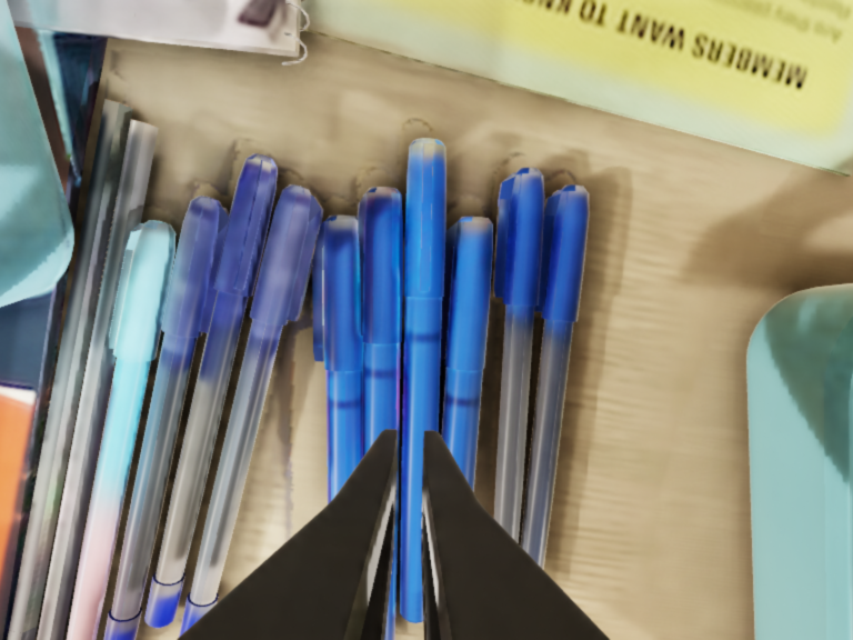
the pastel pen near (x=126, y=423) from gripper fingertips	9.7 cm
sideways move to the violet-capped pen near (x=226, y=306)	5.6 cm to the left
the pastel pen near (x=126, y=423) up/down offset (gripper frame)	2.2 cm down
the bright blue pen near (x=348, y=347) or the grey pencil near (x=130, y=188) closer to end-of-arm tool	The bright blue pen
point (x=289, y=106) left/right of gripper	Left
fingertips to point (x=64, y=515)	12.3 cm
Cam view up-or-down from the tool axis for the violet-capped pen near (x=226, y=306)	Up
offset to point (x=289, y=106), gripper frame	3.8 cm to the left, 6.3 cm up, 8.3 cm forward
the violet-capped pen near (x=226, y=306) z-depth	15.1 cm
